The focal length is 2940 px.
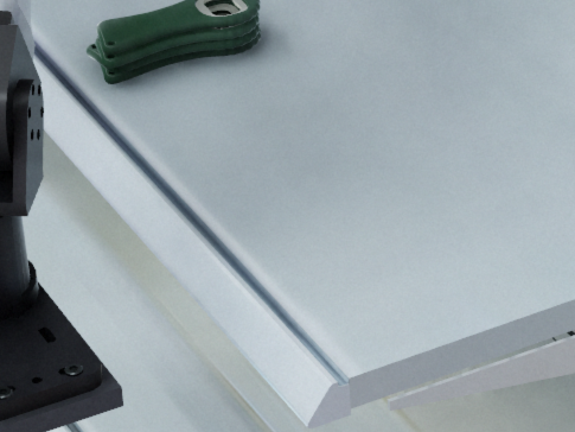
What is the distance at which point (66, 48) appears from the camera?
1850 mm

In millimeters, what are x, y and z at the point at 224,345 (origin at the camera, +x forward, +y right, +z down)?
(2085, -45, 92)

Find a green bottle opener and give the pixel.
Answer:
(178, 58)

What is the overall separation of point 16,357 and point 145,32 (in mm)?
338

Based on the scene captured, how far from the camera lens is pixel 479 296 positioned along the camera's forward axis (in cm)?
159.4

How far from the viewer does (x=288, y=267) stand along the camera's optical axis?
1627mm

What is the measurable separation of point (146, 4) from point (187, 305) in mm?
312

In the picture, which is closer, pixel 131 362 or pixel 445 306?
pixel 445 306

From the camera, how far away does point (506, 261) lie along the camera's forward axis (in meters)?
1.620

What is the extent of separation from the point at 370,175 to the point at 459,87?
4.36 inches

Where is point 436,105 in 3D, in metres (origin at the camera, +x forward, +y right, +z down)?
(1.766, 0.090, -0.067)

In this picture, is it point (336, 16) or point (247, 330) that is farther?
point (336, 16)

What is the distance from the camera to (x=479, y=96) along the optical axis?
177.1 centimetres

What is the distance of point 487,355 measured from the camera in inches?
62.03

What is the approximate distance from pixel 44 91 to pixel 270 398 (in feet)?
1.059

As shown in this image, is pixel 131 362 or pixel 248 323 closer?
pixel 248 323

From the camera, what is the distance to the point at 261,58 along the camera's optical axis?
5.986 feet

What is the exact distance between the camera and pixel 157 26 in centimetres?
181.0
